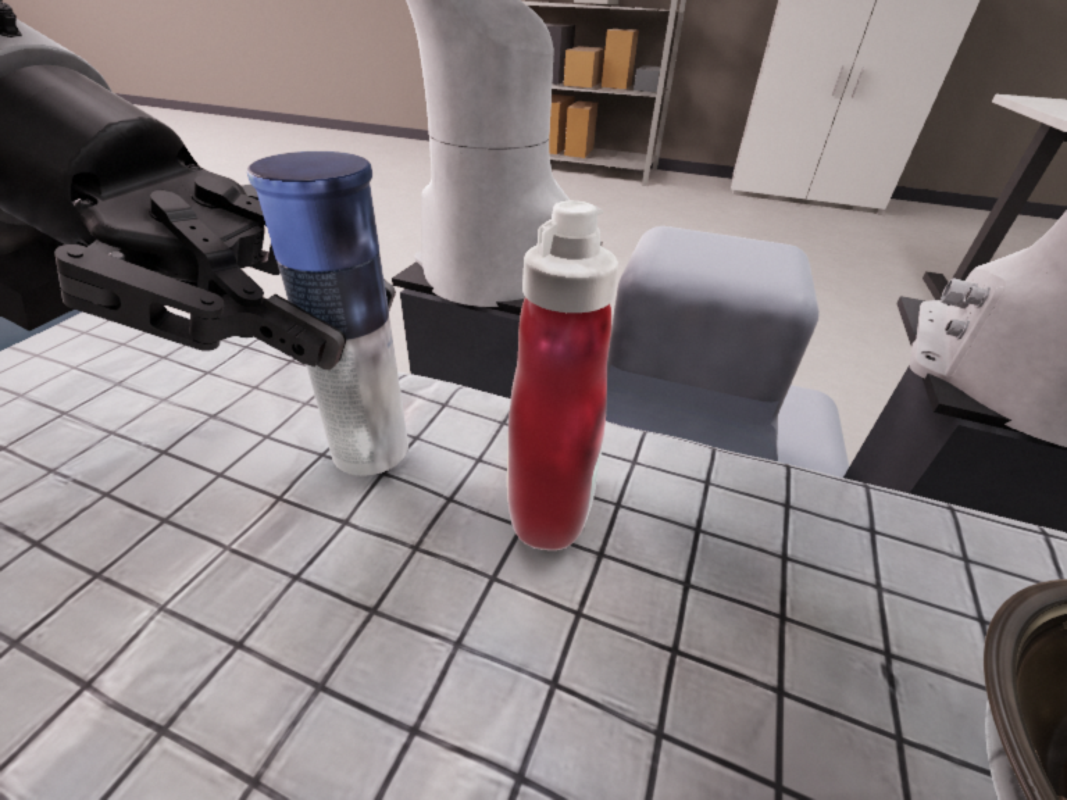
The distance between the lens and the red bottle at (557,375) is 22 centimeters.
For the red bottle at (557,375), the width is 5 centimeters.
